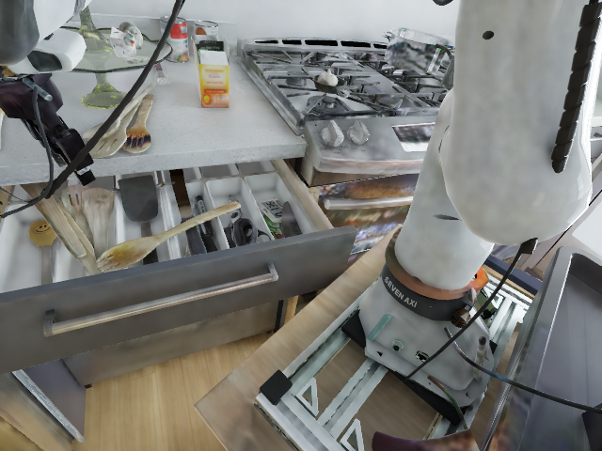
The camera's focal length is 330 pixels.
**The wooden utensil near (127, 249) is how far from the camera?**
about 59.8 cm

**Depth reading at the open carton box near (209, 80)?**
about 79.3 cm

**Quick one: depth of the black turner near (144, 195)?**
about 72.6 cm

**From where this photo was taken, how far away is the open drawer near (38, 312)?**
about 45.9 cm

